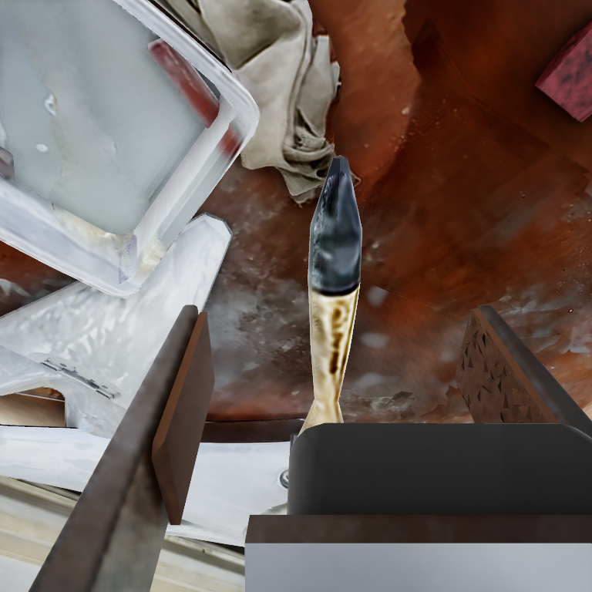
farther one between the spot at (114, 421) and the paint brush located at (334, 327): The spot at (114, 421)
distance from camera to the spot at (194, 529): 568 millimeters
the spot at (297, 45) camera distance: 248 millimeters
